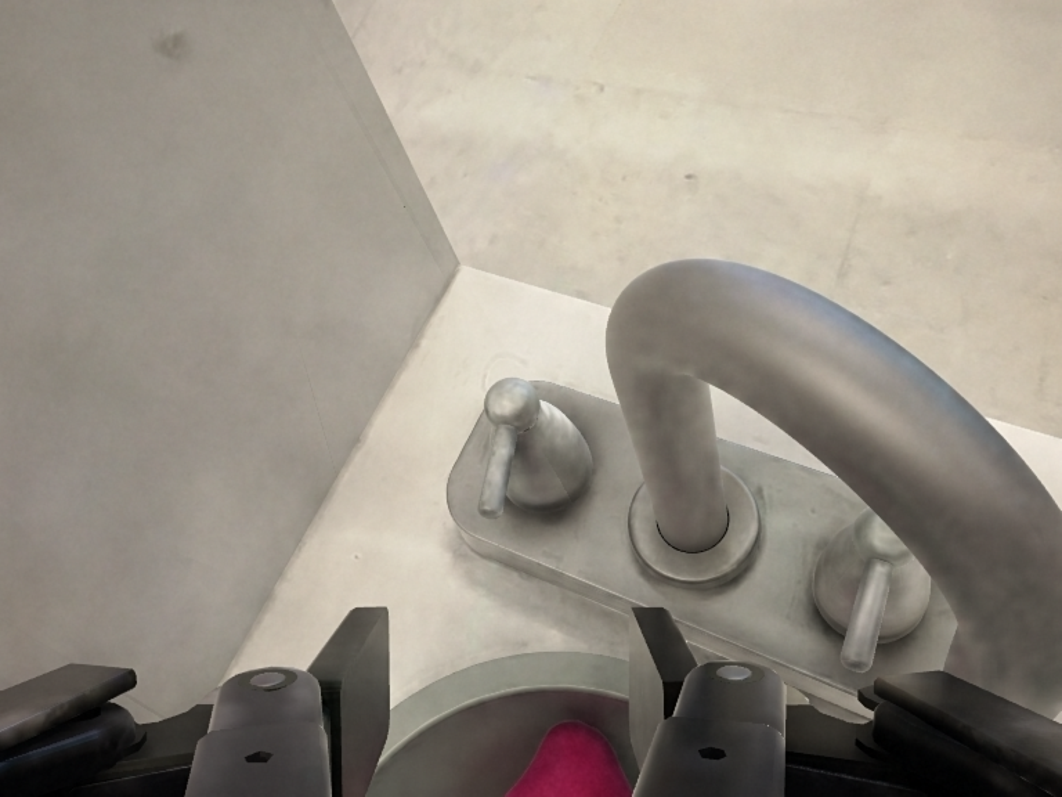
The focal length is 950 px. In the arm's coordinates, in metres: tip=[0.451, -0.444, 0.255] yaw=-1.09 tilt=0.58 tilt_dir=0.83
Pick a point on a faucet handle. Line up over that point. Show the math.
Faucet handle: at (556, 458)
Where the gripper would land: (636, 777)
Gap right in the image ≈ -0.009 m
Gap up in the image ≈ 0.077 m
Image right, in the arm's axes = (cos(yaw), sin(yaw)) = (cos(-1.09), sin(-1.09)) = (0.462, -0.887)
Image up, in the arm's axes = (-sin(yaw), cos(yaw)) = (0.887, 0.462)
Move = gap right * image right + gap up * image up = -0.009 * (0.462, -0.887) + 0.077 * (0.887, 0.462) = (0.064, 0.044) m
Target = tip + move = (0.451, -0.444) + (0.064, 0.044) = (0.515, -0.400) m
Length of the move = sqrt(0.064^2 + 0.044^2) = 0.078 m
Lined up to begin with (within 0.02 m)? 0.078 >= 0.02, so no
